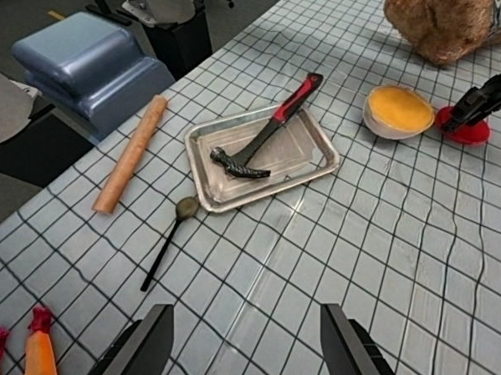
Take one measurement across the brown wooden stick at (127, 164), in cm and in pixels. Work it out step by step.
Actual span ~ 23.5 cm
Endpoints: (101, 212), (164, 97)
Span in pixels = sqrt((164 - 101)**2 + (212 - 97)**2) = 131 px
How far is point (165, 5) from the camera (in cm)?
50.5
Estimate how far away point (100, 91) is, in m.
0.474
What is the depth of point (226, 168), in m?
0.311
